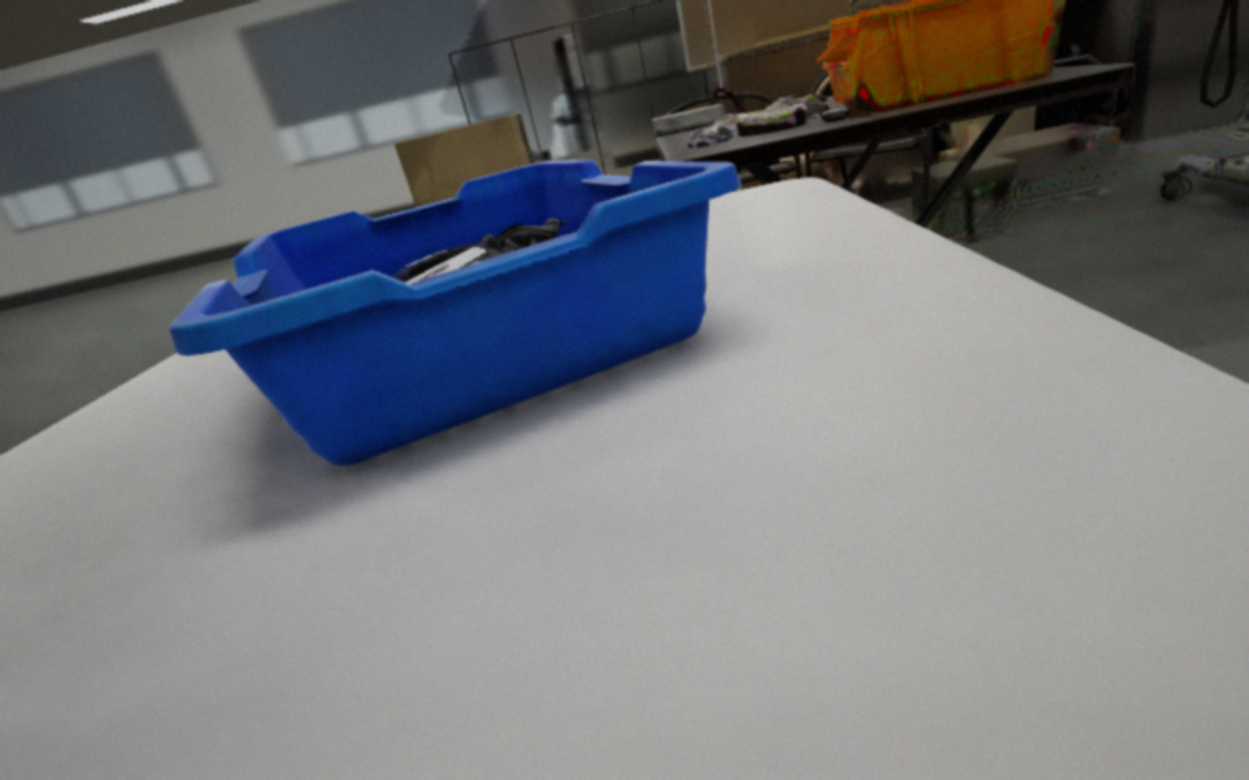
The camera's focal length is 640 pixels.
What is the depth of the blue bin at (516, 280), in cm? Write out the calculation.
Physical size ≈ 20.0 cm
Endpoints: (242, 372), (708, 216)
Size in the image = √((708 − 242)² + (372 − 216)²) = 491 px
Distance from the camera = focal length × physical size ÷ size in the image = 640 × 20.0 ÷ 491 = 26.1 cm
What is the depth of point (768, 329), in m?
0.315
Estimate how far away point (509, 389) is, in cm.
28.6
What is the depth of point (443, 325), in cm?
25.9
